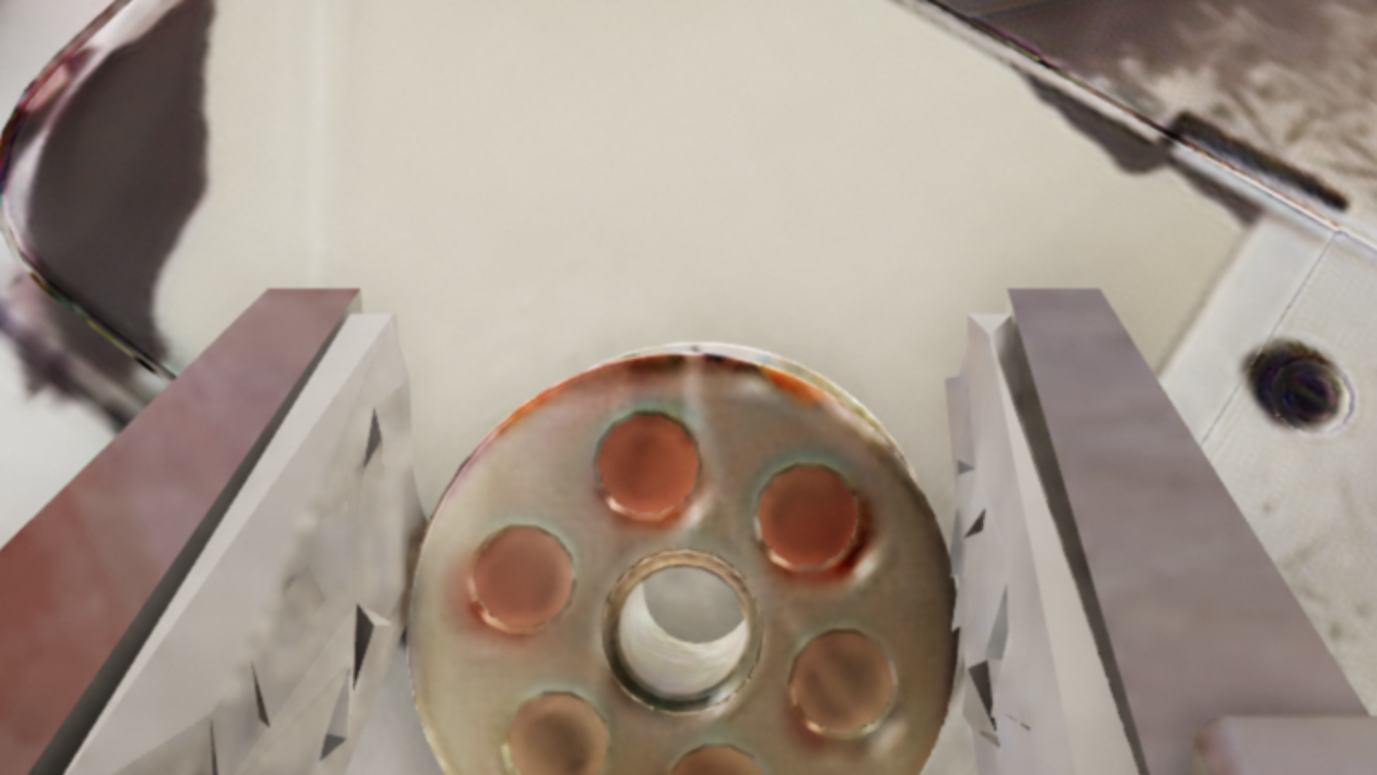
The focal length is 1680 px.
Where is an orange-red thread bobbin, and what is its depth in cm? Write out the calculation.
Position in the image: (821, 657)
Opposite edges: (434, 756), (931, 507)
Size in pixels = √((931 − 434)² + (756 − 507)²) = 556 px
Physical size ≈ 2.6 cm
Distance from the camera = focal length × physical size / size in pixels = 1680 × 2.6 / 556 = 7.9 cm
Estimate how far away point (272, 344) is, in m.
0.073
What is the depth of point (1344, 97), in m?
0.121
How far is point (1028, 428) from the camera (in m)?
0.071
